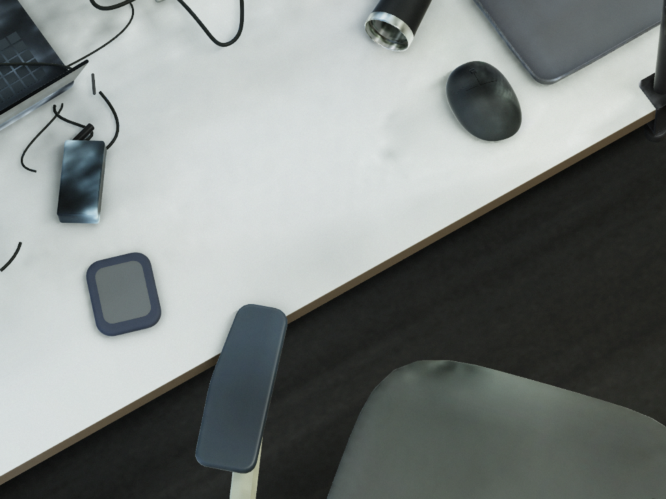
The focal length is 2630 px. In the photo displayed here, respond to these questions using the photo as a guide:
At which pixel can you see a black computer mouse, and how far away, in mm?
[477,100], 3810 mm

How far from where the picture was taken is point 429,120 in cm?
386.0

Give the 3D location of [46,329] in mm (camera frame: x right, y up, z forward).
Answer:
(-408, -114, 3754)

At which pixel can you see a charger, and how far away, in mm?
[87, 172], 3823 mm

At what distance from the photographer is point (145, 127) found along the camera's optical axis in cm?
388.5

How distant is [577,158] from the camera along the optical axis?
3.84 metres

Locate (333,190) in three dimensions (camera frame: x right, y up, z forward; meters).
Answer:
(0.000, 0.085, 3.820)

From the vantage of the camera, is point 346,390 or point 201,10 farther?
point 346,390

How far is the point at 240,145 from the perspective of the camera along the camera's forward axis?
3.86m

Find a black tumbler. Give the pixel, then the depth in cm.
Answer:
(392, 21), 385.1 cm

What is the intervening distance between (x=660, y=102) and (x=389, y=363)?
0.86m

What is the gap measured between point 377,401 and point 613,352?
0.69m

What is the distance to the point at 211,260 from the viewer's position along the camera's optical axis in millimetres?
3785

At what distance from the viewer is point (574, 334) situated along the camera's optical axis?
450.3cm

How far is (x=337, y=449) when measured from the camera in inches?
174.82

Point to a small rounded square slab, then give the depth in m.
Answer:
(127,281), 3.763 m

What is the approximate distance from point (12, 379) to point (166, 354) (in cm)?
22.1

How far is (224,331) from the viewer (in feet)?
12.26

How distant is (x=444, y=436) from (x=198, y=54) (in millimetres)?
678
